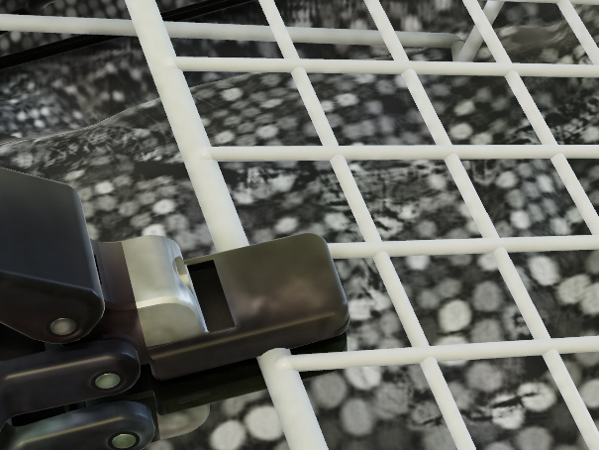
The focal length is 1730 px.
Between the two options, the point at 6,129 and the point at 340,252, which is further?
the point at 6,129

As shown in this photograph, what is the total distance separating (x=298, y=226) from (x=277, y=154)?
27.5 cm

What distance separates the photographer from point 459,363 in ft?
1.929

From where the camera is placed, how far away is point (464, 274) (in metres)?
0.615

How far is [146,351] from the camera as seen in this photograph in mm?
314

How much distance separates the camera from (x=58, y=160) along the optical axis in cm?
67.4

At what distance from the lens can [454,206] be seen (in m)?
0.639

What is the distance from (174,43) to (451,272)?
18.8 cm

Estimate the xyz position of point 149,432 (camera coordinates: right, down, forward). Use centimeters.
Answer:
(-2.8, 3.8, 32.3)

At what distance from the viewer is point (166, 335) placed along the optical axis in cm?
31.2

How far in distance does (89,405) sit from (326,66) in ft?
0.321

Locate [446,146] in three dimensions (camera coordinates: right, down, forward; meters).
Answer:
(0.031, -0.017, 0.372)

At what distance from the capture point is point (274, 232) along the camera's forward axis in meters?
0.629

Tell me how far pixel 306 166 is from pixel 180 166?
0.047m

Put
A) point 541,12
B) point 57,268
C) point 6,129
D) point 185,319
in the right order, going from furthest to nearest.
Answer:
point 541,12 → point 6,129 → point 185,319 → point 57,268

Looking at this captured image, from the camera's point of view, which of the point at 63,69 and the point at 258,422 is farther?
the point at 63,69

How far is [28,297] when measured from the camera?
28.6 centimetres

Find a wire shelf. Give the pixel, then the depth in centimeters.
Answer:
(204, 173), 34.6 centimeters
